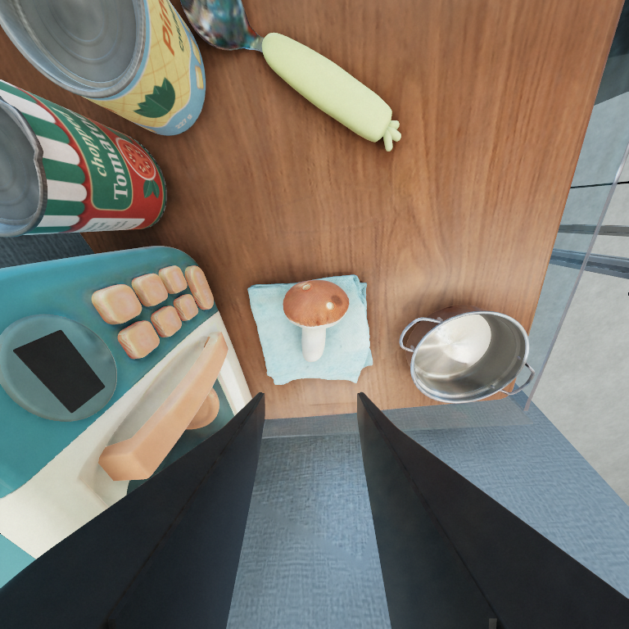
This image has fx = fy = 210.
Point [169, 311] is located 10.9 cm from the end effector's fingertips.
The up/down move of the end effector in its own frame that lines it up with the silver metal pot @ [479, 344] is 0.4 cm up.
Projected onto the approach axis, the distance from the fingertips to the spoon @ [235, 28] comes to 4.3 cm.
